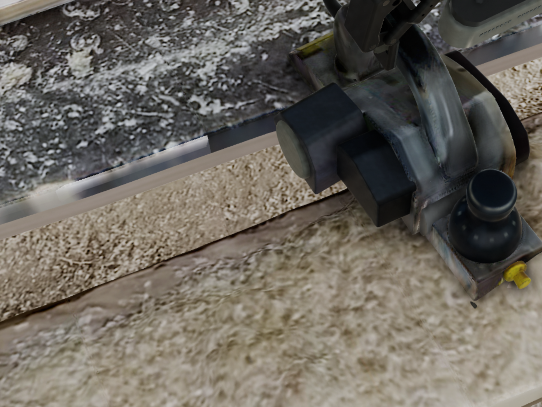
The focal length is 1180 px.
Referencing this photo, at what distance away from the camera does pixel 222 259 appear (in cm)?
103.9

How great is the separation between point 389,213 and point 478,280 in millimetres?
91

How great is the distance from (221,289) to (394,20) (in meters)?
0.269

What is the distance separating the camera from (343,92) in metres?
1.022

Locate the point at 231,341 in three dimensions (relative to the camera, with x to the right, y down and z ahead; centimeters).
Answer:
(-3.3, 11.2, 96.4)

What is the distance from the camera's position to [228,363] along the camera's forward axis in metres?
0.948

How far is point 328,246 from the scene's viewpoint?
1024mm

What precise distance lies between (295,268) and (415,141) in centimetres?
15.0

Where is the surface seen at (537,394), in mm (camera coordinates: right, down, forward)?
(215, 154, 956)

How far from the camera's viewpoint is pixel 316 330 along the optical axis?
0.970 metres

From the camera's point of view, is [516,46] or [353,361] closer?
[353,361]

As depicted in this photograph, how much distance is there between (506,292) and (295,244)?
7.34 inches

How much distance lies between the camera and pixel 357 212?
104.4 cm

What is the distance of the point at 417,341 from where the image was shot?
96.0 centimetres

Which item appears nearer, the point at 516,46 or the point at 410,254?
the point at 410,254

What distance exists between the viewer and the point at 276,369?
941 millimetres
